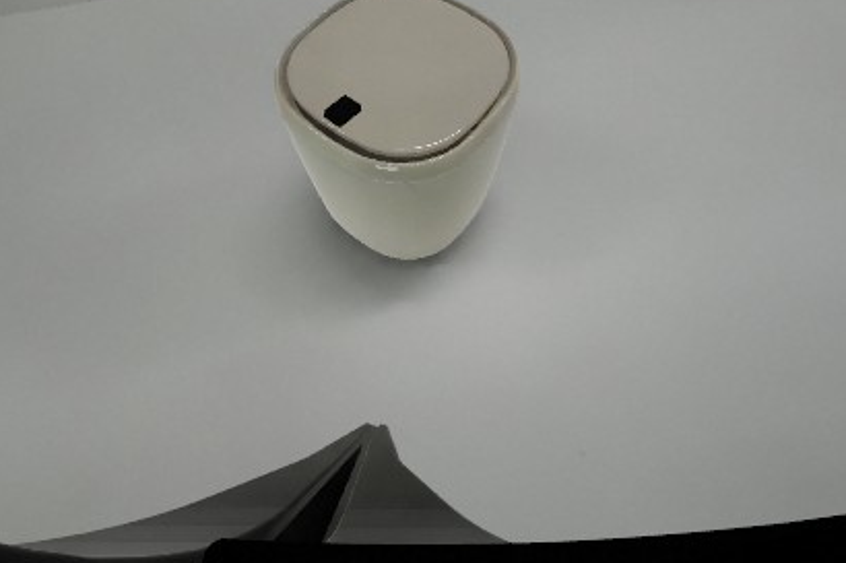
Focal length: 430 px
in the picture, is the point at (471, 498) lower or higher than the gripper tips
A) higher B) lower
B)
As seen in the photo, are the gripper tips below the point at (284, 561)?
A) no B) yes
A)
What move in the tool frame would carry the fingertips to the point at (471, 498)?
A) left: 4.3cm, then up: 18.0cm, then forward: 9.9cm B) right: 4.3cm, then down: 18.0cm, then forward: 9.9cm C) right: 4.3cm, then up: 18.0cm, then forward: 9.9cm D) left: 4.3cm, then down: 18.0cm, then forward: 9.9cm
B)
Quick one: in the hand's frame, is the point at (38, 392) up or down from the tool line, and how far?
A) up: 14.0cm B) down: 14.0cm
B)
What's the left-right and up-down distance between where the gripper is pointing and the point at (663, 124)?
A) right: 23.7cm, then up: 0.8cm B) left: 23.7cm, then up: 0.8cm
A)
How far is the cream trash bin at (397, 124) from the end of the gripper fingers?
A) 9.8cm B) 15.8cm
B)
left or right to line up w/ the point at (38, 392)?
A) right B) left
B)
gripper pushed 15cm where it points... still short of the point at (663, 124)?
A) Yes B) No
A)
